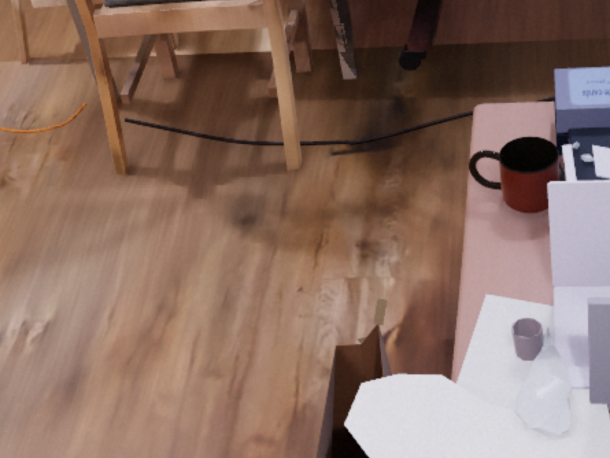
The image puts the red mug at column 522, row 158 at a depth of 2.41 m.
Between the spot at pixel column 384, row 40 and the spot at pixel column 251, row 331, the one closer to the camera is the spot at pixel column 251, row 331.
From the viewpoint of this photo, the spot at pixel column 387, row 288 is 2.95 m away.
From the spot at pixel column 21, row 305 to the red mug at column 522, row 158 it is 1.24 m.
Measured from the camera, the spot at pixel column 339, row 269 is 3.02 m away.
